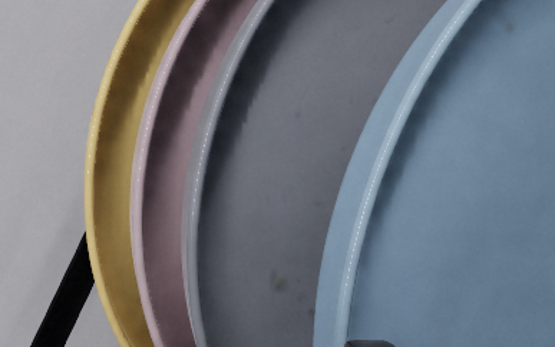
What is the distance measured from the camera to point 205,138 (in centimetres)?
23.9

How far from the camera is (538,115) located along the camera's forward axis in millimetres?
237

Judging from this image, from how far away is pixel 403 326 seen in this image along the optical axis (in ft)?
0.736

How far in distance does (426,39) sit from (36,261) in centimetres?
32.2

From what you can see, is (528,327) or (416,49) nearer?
(416,49)

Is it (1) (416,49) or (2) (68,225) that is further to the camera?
(2) (68,225)

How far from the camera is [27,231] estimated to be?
482mm

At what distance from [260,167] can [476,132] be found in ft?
0.203

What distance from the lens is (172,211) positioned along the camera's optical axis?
11.43 inches

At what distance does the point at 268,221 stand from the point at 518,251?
0.064 m

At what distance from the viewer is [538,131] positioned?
9.35 inches

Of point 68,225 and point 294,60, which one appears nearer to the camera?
point 294,60

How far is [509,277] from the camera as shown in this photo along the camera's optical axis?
23.9 cm

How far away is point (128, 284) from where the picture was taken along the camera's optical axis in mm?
316

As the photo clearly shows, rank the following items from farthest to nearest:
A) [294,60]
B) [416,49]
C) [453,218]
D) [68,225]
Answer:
[68,225], [294,60], [453,218], [416,49]

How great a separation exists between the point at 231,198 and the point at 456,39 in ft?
0.239

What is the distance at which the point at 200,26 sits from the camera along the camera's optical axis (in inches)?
11.30

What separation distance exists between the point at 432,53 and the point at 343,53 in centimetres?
8.5

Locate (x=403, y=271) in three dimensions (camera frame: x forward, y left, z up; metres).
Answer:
(0.222, -0.026, -0.020)

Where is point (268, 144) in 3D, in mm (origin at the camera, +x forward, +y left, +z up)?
(270, 2, 7)

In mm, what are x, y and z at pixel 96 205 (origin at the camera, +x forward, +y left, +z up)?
(305, 51, -9)

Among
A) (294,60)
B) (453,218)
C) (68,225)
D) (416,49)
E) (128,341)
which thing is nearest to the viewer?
(416,49)

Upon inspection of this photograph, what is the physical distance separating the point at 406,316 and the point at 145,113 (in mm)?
85
